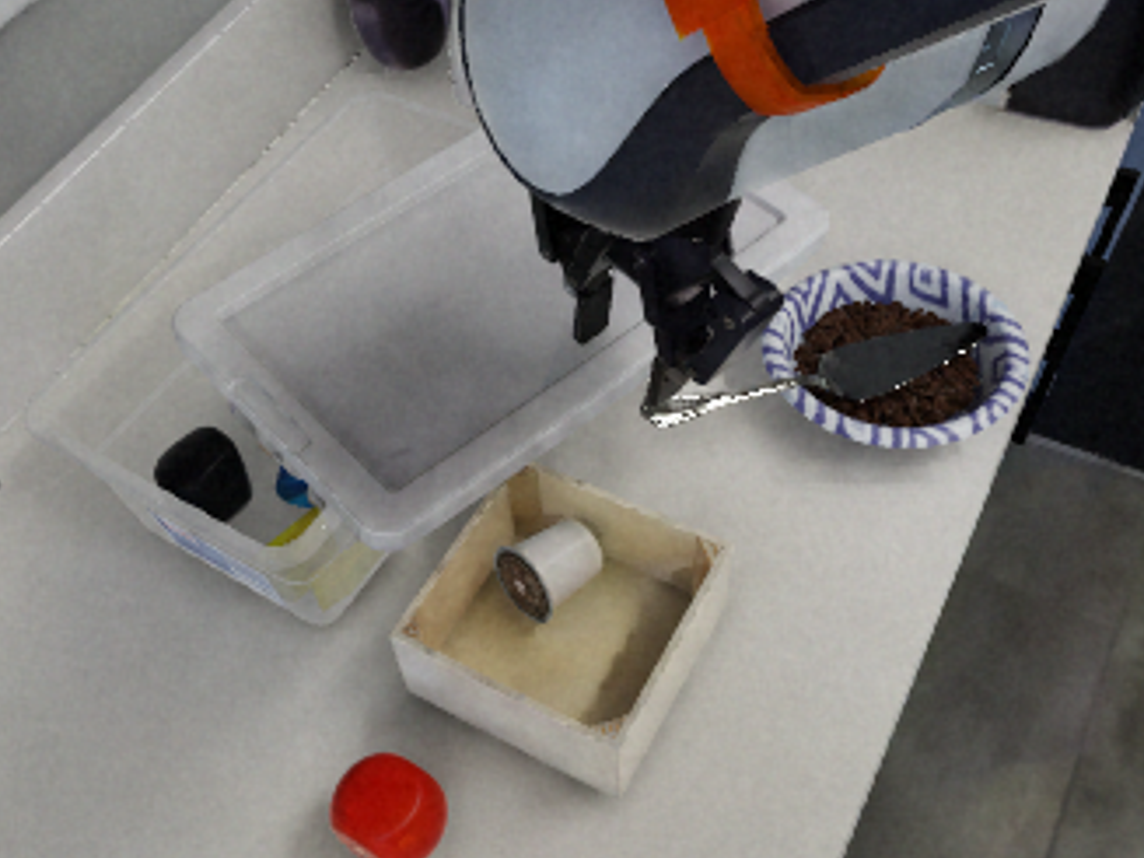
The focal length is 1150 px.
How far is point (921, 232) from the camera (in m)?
0.79
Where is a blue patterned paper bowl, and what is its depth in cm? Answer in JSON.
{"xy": [813, 299], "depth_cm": 73.0}
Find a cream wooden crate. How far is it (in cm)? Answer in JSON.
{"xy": [516, 677], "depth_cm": 63.3}
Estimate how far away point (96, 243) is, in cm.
80.3
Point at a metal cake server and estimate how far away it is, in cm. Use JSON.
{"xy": [897, 358], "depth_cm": 69.5}
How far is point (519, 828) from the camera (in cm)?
59.3
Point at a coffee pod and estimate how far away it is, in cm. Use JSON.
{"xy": [540, 562], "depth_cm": 62.3}
